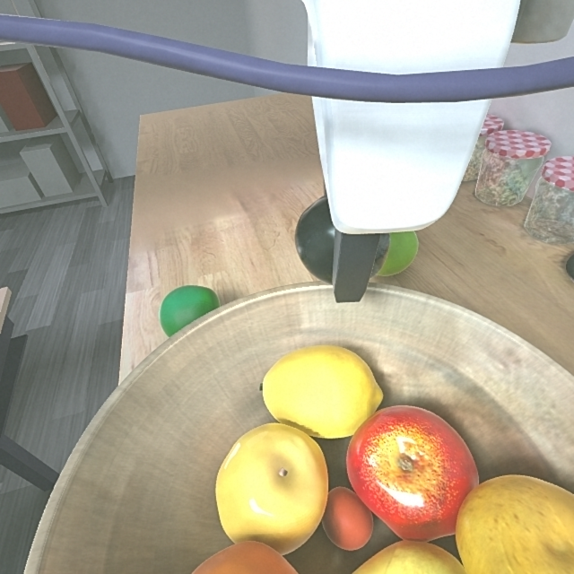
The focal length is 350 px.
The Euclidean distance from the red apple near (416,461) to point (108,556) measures 7 inches.
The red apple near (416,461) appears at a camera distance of 8 inches.
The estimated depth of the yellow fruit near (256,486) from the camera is 8 inches.
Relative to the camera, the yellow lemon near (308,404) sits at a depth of 9 inches.
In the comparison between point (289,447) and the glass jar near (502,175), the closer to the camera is point (289,447).
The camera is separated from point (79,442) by 8 inches.
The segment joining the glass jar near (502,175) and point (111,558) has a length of 25 inches.
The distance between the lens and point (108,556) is 8 inches.
